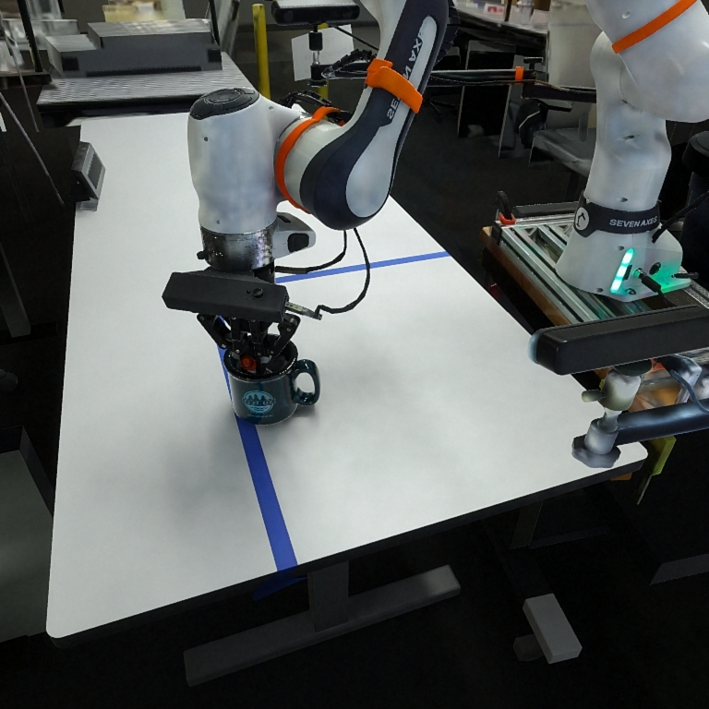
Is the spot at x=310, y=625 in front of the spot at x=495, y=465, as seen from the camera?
no
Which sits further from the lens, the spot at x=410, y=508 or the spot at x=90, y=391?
The spot at x=90, y=391 is further.
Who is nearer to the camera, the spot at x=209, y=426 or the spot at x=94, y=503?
It's the spot at x=94, y=503.
